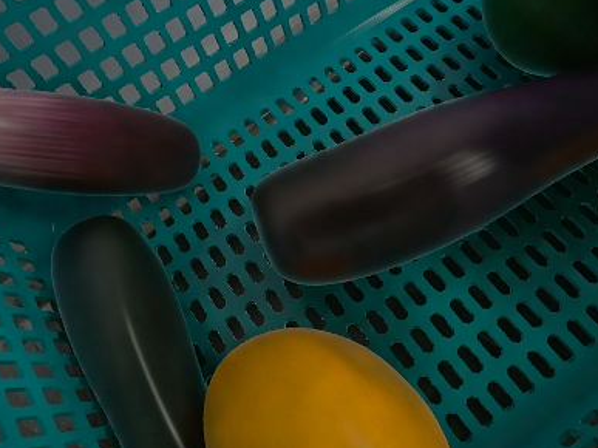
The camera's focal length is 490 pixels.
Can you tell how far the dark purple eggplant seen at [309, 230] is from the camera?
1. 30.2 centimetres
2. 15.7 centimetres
2
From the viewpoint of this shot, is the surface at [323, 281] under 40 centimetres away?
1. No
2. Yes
2
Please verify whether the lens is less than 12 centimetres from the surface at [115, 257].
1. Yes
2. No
2
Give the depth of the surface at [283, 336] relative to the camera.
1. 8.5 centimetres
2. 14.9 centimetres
2
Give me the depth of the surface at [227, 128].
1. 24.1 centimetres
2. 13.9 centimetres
1
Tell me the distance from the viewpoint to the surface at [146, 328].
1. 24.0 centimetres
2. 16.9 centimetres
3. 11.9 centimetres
2
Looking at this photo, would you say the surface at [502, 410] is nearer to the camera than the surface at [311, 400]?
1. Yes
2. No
2
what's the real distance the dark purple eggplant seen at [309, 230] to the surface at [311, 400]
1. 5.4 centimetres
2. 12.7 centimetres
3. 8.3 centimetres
1
